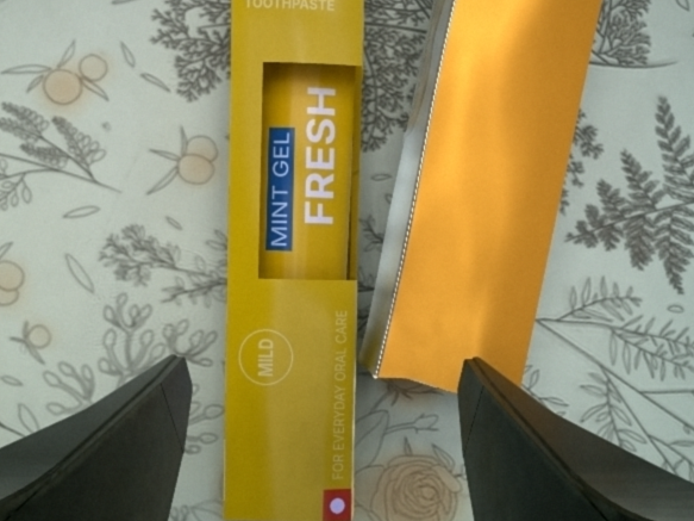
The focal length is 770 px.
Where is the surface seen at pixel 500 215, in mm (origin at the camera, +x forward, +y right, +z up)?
(190, 38, 11)

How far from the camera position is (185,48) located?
0.236 meters

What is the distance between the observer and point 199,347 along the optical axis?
237mm

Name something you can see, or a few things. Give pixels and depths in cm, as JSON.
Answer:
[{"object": "yellow toothpaste box", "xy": [285, 478], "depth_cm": 20.4}, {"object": "orange toothpaste box", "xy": [483, 280], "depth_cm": 19.0}]

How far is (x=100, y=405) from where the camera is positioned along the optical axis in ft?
0.365

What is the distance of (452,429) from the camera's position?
0.794 ft

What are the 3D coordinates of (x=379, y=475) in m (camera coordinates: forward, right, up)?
(0.241, 0.010, -0.067)

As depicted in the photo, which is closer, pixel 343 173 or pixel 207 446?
pixel 343 173

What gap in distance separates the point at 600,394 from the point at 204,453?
0.126 meters

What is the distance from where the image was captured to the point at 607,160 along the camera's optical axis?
0.243 m

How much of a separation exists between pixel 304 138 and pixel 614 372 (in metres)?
0.123

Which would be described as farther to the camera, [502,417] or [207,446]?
[207,446]

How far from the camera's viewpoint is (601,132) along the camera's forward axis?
0.243 metres

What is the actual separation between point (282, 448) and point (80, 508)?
0.369 feet

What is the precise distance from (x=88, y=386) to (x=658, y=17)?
0.213 metres

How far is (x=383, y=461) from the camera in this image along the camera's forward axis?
0.790ft

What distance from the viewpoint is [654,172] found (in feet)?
0.801

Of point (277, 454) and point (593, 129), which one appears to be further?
point (593, 129)
